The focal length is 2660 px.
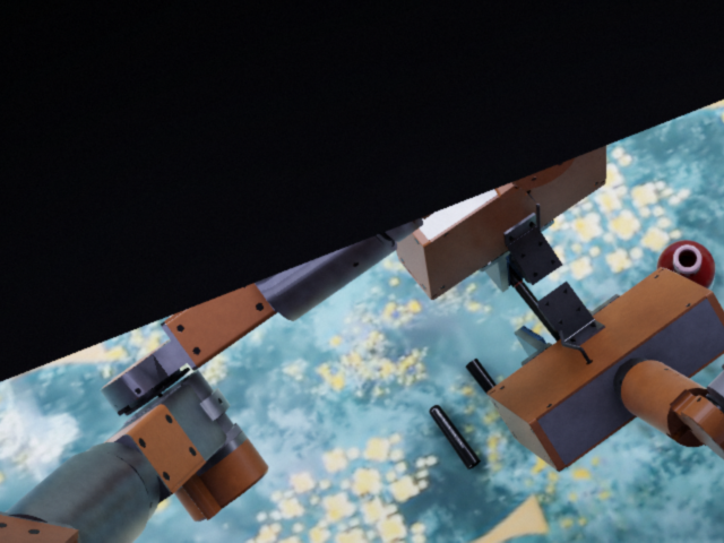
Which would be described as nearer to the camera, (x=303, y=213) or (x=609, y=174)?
(x=303, y=213)

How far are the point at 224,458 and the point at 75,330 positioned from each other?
0.32m

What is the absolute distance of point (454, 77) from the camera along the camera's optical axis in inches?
53.01

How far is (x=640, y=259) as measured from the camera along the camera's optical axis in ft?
6.84

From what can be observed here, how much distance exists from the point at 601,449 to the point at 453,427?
11.5 centimetres

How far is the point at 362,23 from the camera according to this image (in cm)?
124.5

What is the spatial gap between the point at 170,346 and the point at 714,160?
0.55 meters

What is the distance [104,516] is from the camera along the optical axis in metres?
1.60

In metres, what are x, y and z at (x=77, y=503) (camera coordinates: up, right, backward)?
(-0.139, -0.170, -1.589)

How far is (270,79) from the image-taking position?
49.79 inches

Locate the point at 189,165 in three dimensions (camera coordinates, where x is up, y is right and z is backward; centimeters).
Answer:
(5.3, -8.6, -132.3)

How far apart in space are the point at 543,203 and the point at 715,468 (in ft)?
0.91

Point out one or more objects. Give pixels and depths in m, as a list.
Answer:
- black pen cap (448, 427): 2.039 m
- black pen barrel (475, 370): 2.054 m

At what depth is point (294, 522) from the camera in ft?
6.69

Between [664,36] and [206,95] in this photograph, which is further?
[664,36]

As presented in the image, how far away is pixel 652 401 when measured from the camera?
1750 mm

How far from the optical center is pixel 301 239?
58.12 inches

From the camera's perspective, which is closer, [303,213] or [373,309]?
[303,213]
